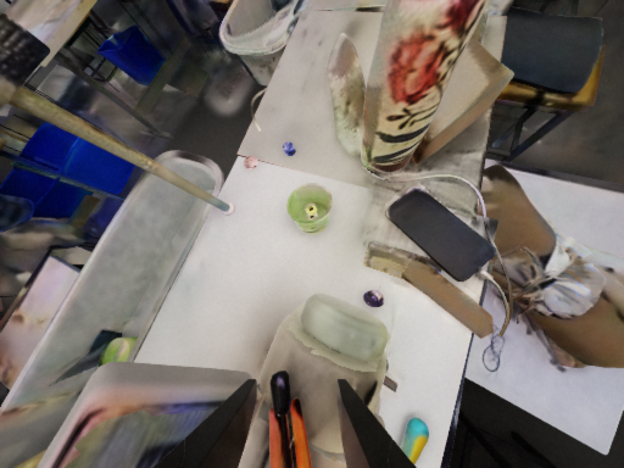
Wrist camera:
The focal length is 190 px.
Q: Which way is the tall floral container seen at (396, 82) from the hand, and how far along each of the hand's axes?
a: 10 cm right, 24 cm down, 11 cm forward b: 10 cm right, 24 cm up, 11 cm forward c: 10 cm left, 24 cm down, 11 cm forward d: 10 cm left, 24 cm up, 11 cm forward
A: b
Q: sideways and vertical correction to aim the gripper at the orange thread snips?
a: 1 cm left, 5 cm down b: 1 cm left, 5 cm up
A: a
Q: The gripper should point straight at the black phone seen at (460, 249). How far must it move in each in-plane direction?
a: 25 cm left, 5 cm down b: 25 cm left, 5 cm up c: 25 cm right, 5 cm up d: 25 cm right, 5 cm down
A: c
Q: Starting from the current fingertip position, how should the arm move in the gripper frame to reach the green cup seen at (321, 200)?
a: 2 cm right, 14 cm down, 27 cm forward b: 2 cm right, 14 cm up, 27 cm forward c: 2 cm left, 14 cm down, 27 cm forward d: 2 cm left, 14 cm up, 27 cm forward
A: b
